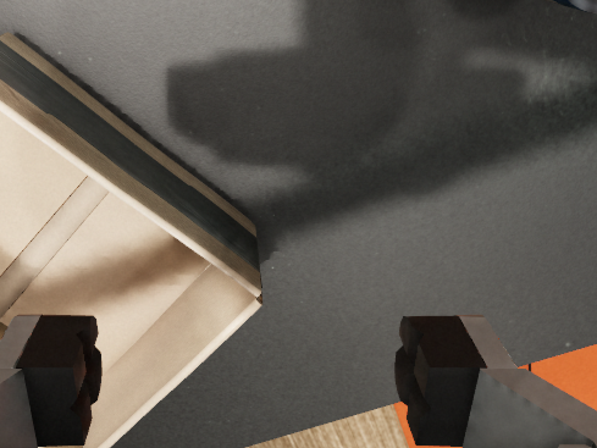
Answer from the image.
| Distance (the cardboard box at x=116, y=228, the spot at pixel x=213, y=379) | 16.5 centimetres |
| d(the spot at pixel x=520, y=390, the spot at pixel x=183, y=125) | 33.9 centimetres |
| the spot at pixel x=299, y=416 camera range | 53.8 centimetres |
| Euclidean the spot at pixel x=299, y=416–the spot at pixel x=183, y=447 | 10.9 centimetres |
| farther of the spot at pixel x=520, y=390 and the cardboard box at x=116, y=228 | the cardboard box at x=116, y=228 |
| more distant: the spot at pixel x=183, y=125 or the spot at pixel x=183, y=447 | the spot at pixel x=183, y=447 |
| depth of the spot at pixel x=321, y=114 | 41.2 centimetres |
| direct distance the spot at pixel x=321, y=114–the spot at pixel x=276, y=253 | 11.2 centimetres |
